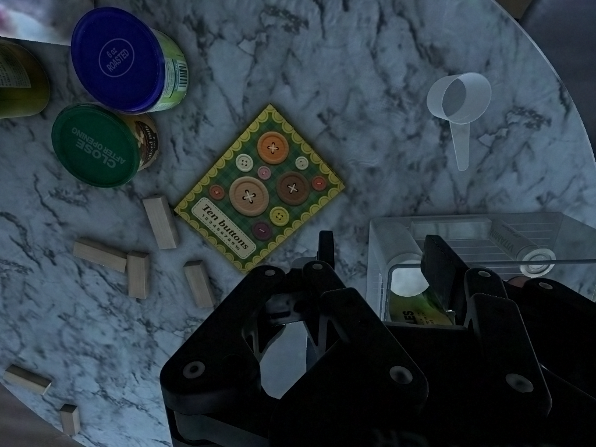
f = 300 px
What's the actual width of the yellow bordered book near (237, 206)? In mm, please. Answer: 131
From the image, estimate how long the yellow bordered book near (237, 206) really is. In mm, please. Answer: 188
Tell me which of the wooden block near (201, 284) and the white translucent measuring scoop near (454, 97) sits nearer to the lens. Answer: white translucent measuring scoop
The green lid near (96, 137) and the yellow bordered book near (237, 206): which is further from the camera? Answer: yellow bordered book
